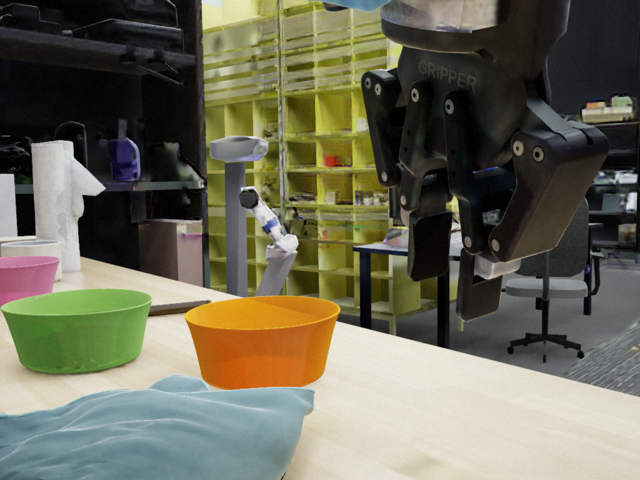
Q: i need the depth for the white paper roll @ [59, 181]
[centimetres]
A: About 107.3 centimeters
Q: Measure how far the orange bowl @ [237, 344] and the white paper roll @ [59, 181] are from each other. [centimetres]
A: About 73.0 centimeters
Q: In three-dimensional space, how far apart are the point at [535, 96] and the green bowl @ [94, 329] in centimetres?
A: About 38.3 centimeters
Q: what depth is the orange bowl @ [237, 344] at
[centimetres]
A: About 45.8 centimeters
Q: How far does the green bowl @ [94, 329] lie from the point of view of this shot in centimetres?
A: About 51.8 centimeters
